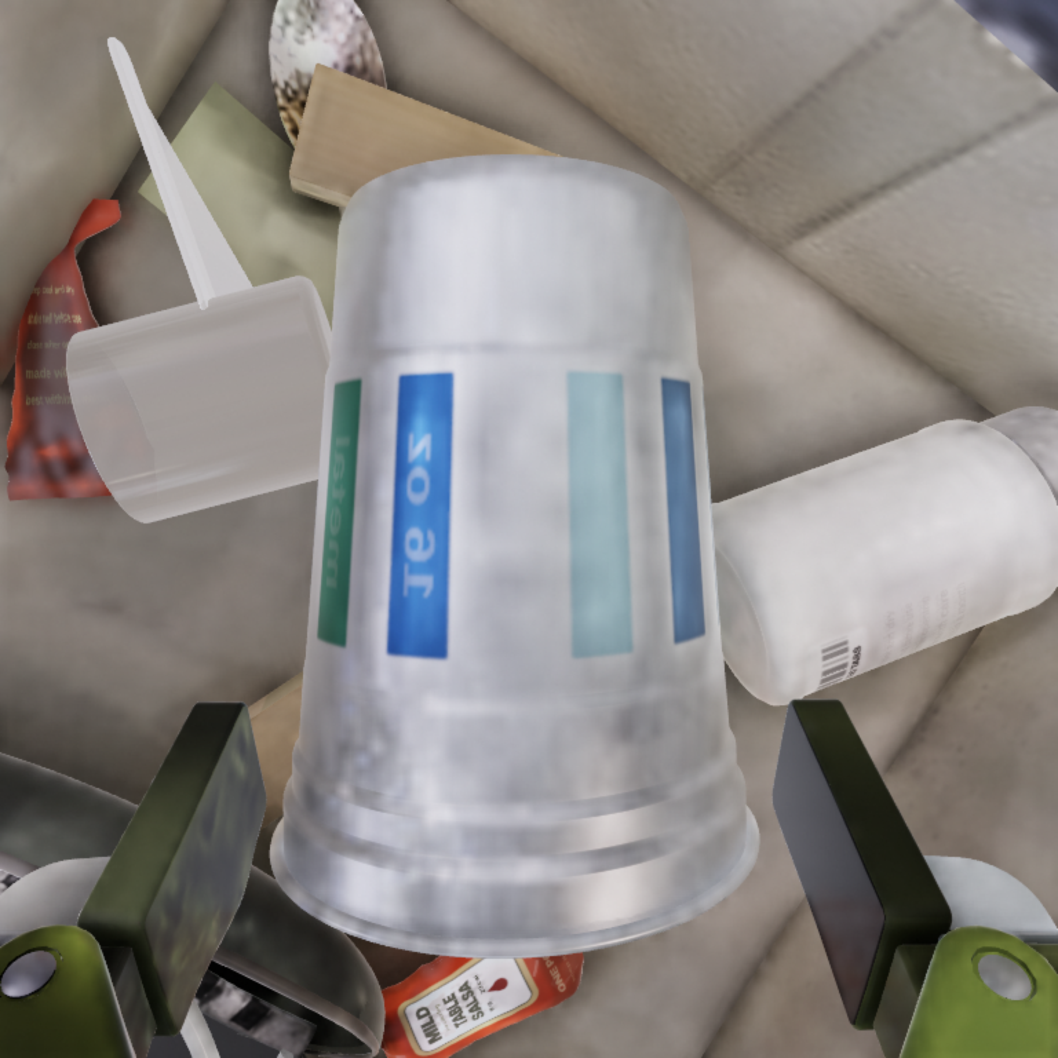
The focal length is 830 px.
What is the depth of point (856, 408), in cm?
23.6
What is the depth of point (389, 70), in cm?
20.2
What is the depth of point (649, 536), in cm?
13.7
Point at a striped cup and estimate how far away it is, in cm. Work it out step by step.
Pixel: (553, 737)
Edges: (502, 958), (591, 161)
Apparent size = sqrt((591 - 502)^2 + (958 - 161)^2) = 802 px
Real size: about 12.6 cm
Distance = focal length * real size / apparent size = 830 * 12.6 / 802 = 13.0 cm
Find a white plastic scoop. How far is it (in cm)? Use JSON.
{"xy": [179, 409], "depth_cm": 16.4}
